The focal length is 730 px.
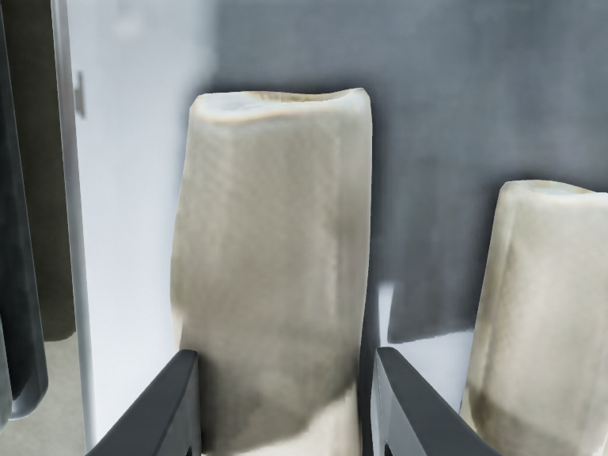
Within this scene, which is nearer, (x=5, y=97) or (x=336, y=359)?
(x=336, y=359)

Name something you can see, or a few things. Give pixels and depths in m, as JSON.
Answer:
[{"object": "beige cylindrical roll", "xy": [292, 355], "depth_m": 0.109}]

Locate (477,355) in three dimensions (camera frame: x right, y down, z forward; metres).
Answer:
(0.028, 0.020, 0.117)

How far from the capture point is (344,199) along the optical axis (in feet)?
0.340

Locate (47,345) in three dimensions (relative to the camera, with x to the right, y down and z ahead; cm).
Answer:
(-28.4, 13.0, 80.7)

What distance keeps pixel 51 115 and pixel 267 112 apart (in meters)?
0.691

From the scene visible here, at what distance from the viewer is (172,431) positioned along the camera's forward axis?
0.088m

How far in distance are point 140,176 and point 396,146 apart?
0.136 ft

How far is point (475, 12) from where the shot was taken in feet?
0.368

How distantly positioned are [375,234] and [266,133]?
32 millimetres

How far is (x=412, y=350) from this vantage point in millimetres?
128

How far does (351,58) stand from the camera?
113 millimetres

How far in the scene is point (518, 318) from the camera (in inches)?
4.21

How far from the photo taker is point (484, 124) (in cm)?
11.7

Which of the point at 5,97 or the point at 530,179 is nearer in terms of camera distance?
the point at 530,179

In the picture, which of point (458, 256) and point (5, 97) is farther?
point (5, 97)

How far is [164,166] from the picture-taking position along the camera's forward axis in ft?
0.385
